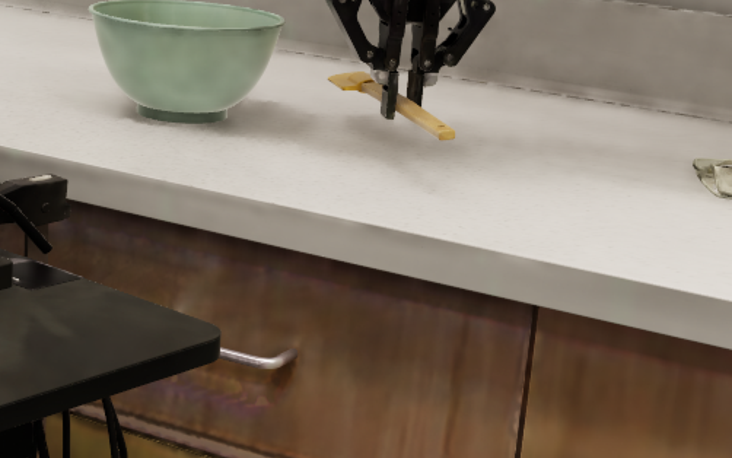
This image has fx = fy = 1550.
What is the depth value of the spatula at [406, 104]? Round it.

120 cm

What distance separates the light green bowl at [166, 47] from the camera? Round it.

124 cm

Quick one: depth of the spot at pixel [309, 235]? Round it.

106 cm

